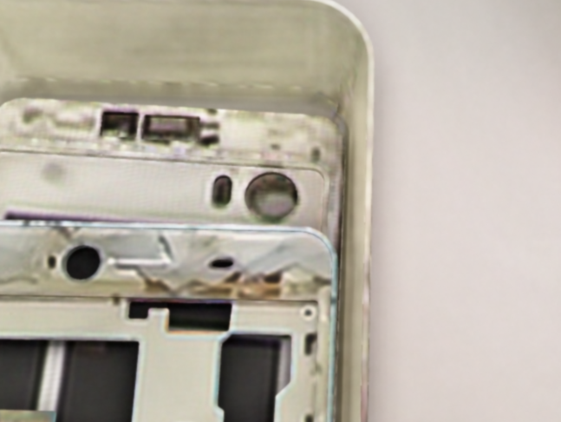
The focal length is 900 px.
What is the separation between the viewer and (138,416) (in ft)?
0.54

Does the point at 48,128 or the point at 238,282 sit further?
the point at 48,128

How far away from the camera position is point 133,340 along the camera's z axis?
0.17 metres

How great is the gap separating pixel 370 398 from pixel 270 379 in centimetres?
2.5

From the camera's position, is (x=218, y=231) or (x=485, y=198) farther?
(x=485, y=198)

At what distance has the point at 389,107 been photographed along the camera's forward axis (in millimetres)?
205

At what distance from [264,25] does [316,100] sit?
29 mm

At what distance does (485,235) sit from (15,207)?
0.324 ft

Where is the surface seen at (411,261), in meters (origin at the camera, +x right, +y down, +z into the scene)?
(0.028, 0.011, 0.193)

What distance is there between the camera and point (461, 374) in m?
0.18

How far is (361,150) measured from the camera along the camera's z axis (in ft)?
0.55

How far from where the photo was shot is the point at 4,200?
188 mm

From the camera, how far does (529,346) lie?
0.607ft

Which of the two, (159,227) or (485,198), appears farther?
(485,198)

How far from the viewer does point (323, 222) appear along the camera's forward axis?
0.18 m

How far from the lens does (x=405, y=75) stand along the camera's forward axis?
0.21 meters

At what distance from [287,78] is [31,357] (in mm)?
78

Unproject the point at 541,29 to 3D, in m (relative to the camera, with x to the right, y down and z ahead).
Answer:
(0.062, -0.043, 0.209)

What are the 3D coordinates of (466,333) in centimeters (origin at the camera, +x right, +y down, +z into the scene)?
(3.9, 2.6, 18.7)

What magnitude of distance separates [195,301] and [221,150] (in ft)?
0.12
